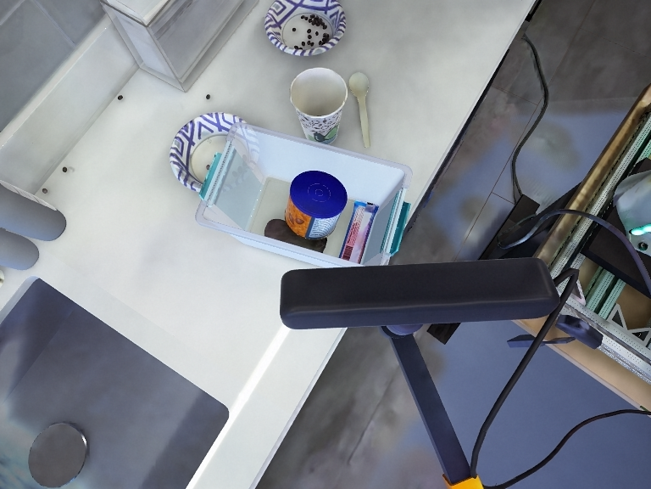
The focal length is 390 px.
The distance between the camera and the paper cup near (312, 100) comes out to 66.5 centimetres.
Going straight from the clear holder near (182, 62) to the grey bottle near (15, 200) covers 34.4 centimetres.
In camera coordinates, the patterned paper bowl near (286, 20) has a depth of 76.1 centimetres.
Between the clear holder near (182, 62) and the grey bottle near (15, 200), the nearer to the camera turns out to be the grey bottle.
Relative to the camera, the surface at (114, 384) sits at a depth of 76.3 centimetres.
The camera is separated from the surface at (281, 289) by 25.1 centimetres.
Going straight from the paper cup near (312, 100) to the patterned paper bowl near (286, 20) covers 22.0 centimetres.
